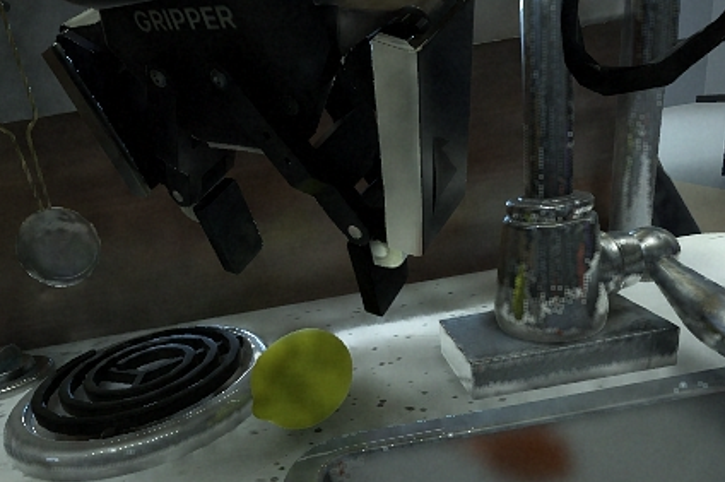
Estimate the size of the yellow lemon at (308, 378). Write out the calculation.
Real span ≈ 4.2 cm
Endpoints: (251, 378), (351, 378)
Apparent span = 351 - 251 = 100 px
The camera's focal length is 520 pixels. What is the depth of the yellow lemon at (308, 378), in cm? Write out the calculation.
Depth = focal length × real span / apparent span = 520 × 4.2 / 100 = 21.8 cm
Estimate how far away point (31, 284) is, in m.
0.355
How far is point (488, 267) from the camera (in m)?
0.375
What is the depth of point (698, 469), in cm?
21.2
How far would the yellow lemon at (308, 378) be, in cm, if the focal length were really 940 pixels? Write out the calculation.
Depth = focal length × real span / apparent span = 940 × 4.2 / 100 = 39.5 cm
